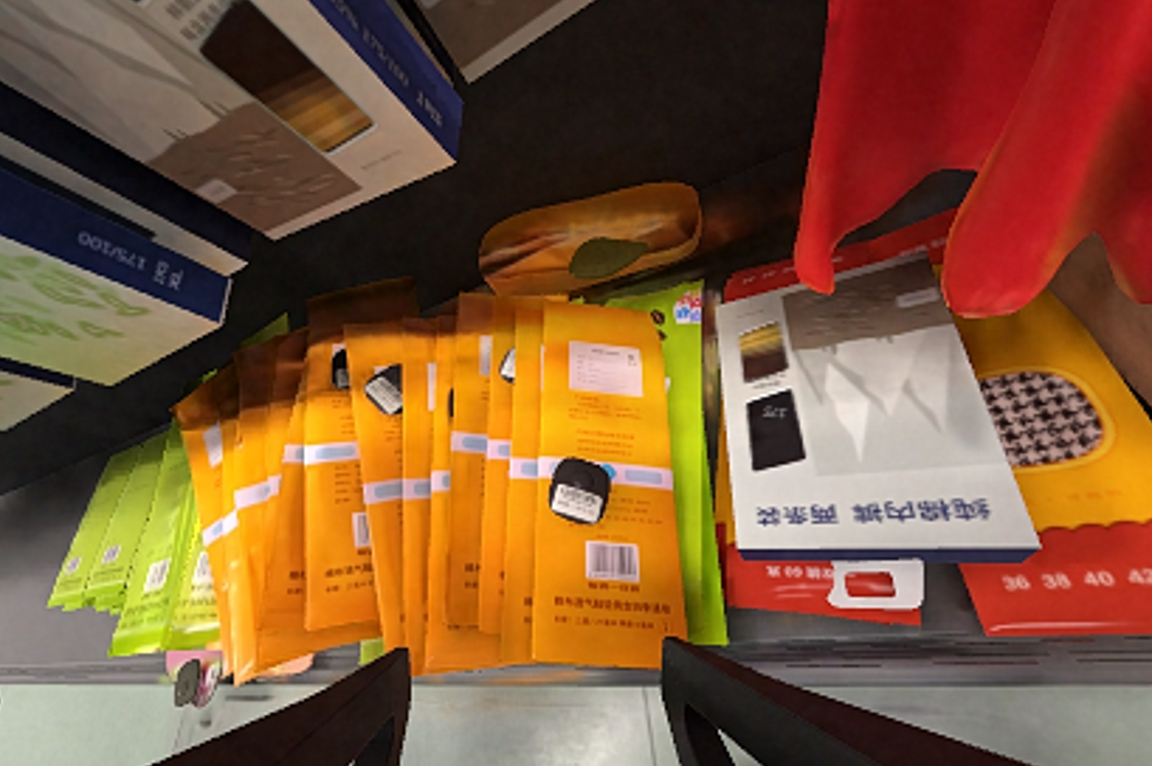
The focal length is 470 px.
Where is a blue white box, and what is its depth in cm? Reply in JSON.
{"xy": [902, 457], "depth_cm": 26.9}
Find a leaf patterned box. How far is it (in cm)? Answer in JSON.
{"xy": [7, 237], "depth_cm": 20.0}
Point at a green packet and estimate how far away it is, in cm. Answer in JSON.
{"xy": [683, 347], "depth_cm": 39.7}
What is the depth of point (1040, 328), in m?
0.300
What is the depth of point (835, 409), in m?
0.300
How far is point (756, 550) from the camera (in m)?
0.293
